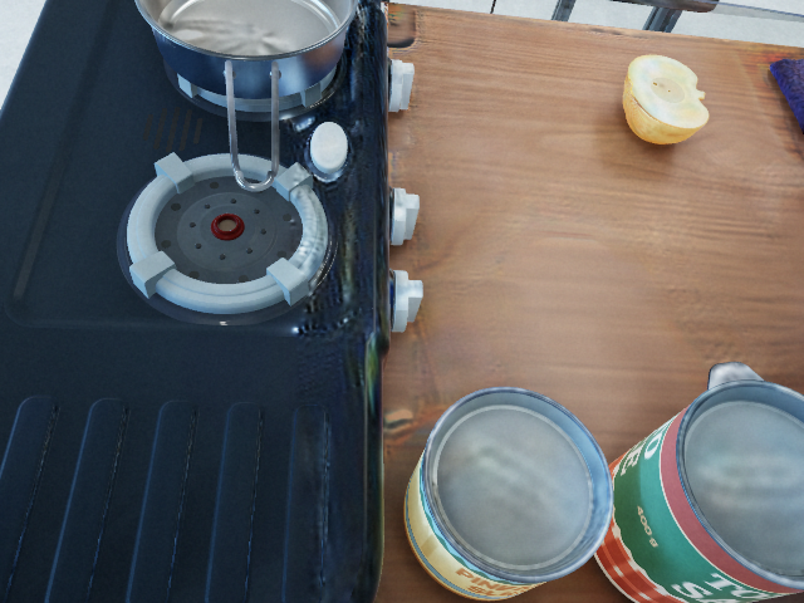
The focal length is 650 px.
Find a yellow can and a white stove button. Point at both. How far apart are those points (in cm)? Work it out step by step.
Yellow can: pixel (481, 499), depth ≈ 22.3 cm
White stove button: pixel (333, 153), depth ≈ 30.0 cm
Offset across the image ≈ 14.8 cm
Depth offset = 30.0 - 22.3 = 7.7 cm
Distance = √(offset across the image² + depth offset²) = √(14.8² + 7.7²) = 16.7 cm
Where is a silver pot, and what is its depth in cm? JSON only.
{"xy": [253, 50], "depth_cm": 31.6}
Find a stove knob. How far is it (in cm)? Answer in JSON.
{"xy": [412, 292], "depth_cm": 28.4}
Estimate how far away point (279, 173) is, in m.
0.285
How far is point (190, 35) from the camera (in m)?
0.316
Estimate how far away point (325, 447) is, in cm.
23.0
